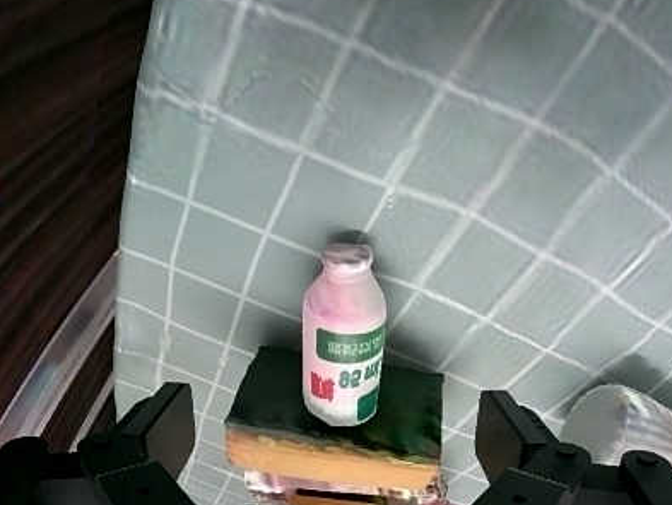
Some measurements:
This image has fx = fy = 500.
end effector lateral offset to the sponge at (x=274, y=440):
Left 1.2 inches
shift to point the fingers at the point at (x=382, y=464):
Right 0.8 inches, down 2.3 inches
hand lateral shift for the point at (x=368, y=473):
Right 0.5 inches
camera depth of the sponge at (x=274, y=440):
9.1 inches
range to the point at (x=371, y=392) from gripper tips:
3.4 inches
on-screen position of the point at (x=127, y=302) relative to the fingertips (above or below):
Above
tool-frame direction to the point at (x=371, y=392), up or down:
Down
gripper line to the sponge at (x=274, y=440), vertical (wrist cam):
Down 1.9 inches
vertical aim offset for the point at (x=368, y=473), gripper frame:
Down 2.6 inches
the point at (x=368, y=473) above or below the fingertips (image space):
Below
